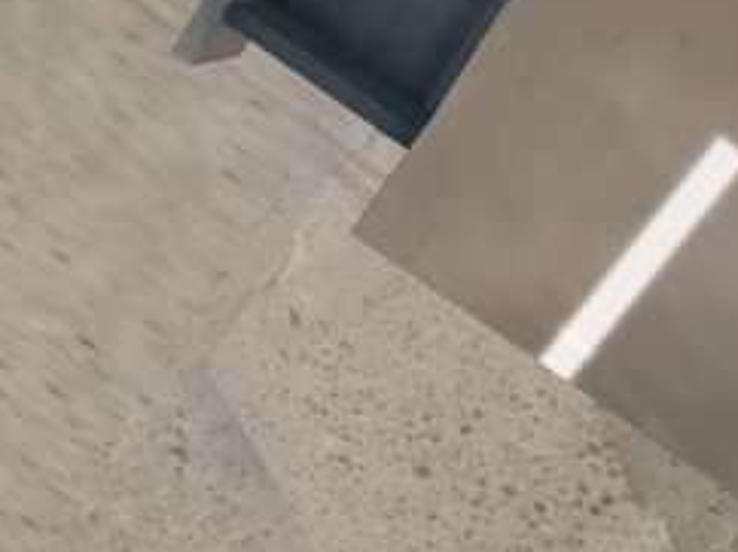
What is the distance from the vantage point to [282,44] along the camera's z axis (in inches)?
42.13

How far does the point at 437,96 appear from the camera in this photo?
3.754 ft

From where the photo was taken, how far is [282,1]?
3.781ft

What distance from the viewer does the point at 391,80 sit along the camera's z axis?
114.9 centimetres

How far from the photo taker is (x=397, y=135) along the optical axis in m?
1.068

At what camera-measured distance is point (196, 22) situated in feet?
3.490

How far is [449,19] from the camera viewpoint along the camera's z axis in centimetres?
112.6

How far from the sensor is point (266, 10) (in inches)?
43.88

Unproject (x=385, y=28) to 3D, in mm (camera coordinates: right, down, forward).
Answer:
(15, -218, 1139)

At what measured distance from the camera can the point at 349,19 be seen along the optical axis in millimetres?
1144

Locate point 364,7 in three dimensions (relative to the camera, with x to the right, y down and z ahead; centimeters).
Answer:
(-0.3, -23.6, 113.9)

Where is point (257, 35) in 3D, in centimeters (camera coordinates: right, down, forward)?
(-8.9, -19.7, 107.2)
